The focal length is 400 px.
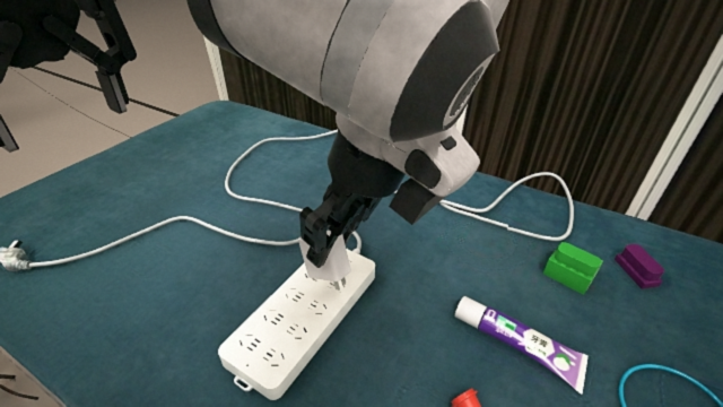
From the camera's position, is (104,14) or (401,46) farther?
(104,14)

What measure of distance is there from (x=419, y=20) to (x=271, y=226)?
1.814 feet

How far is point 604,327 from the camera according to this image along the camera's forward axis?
1.780 feet

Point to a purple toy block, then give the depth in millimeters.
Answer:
(641, 267), 597 millimeters

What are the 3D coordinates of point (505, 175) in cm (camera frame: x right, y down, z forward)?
(45.0, -8.7, 125.7)

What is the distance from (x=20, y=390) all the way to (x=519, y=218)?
4.622 ft

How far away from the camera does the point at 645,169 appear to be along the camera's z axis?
994 mm

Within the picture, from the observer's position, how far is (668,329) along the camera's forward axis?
1.775ft

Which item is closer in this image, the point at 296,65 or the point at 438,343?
the point at 296,65

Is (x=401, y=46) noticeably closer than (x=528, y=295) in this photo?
Yes

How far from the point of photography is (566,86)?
1.023 metres

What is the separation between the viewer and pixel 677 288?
59.7cm

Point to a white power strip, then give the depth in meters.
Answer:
(260,340), 0.486 meters

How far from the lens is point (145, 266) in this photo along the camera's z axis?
619 millimetres

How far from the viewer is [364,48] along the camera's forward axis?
0.641ft

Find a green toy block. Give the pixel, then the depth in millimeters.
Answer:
(577, 265), 575 millimeters

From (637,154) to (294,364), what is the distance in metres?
0.973

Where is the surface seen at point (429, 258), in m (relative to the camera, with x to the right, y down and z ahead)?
(0.109, 0.087, 0.640)

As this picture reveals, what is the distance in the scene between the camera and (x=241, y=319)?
54.5cm

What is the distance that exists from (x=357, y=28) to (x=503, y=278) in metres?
0.508
